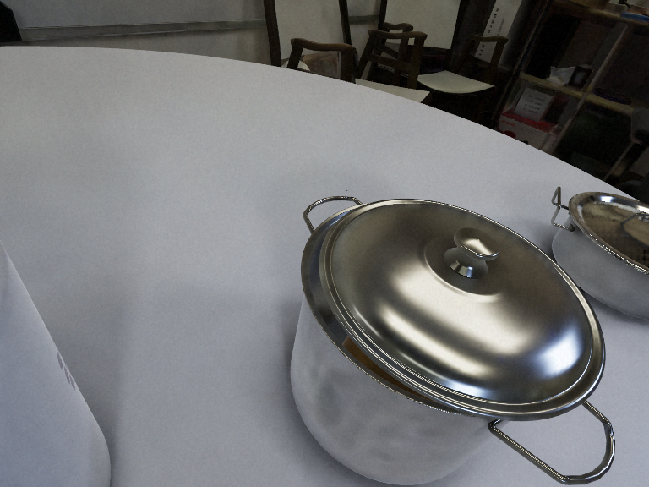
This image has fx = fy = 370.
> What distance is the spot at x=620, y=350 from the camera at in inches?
8.4 inches
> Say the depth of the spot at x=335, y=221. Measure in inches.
5.8 inches
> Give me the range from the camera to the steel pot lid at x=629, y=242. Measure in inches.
9.2 inches
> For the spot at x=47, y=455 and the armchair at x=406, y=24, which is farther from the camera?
the armchair at x=406, y=24
